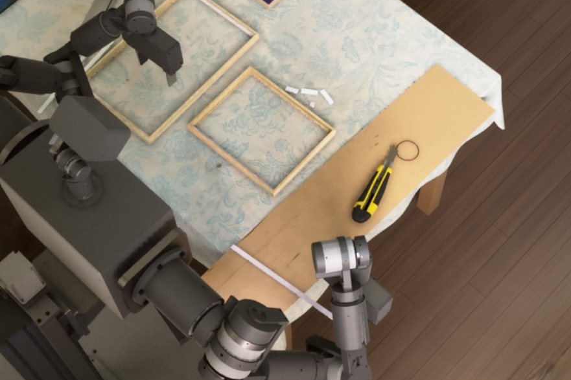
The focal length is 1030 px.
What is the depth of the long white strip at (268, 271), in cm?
234.9
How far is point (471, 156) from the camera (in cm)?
331.5
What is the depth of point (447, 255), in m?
3.159
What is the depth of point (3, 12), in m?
2.600
